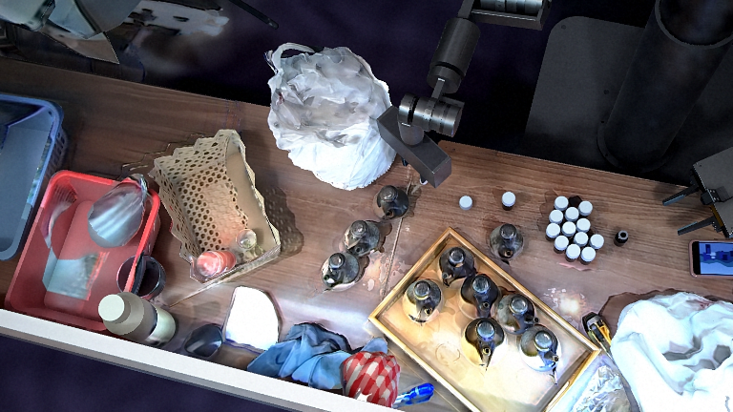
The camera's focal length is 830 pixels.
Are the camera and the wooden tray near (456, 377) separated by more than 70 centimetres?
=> Yep.
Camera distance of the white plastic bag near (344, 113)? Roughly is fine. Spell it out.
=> One hundred seventy centimetres.
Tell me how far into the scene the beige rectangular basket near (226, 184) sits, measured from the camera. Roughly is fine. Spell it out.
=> One hundred eighty-one centimetres.
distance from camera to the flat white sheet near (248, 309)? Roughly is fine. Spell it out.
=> One hundred seventy-one centimetres.
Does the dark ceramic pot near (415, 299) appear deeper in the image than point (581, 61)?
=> Nope.
